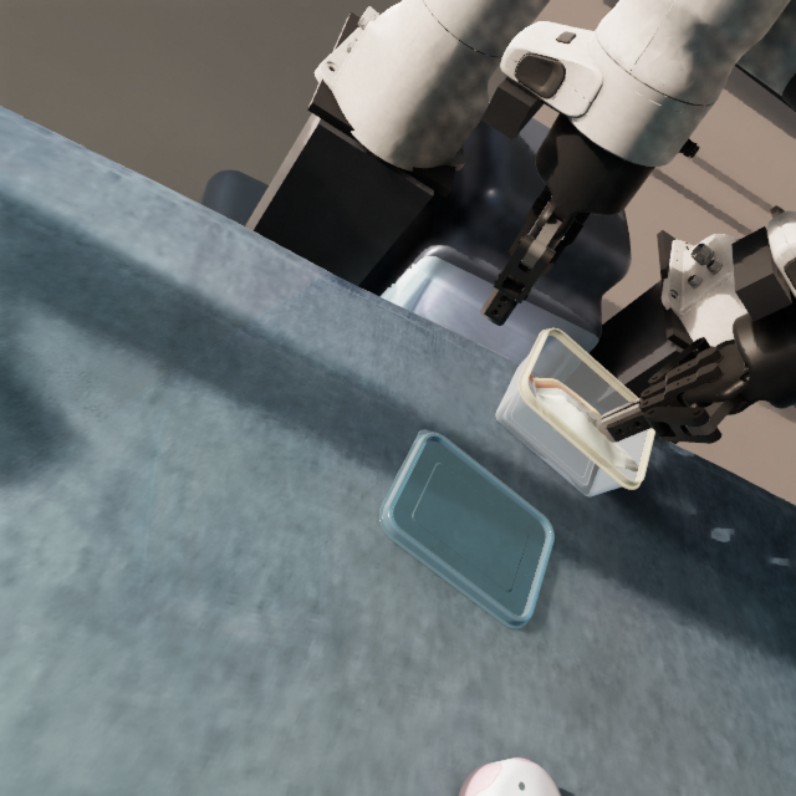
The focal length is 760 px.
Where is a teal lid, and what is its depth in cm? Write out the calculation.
Position in the image: (467, 524)
Edges: (398, 473), (542, 581)
Size in the image = sqrt((542 - 398)^2 + (581 - 473)^2) = 180 px
Physical size ≈ 14.7 cm
Depth = focal length * physical size / size in the image = 760 * 14.7 / 180 = 62.1 cm
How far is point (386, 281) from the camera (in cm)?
94.2
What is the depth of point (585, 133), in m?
0.48
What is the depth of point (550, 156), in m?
0.52
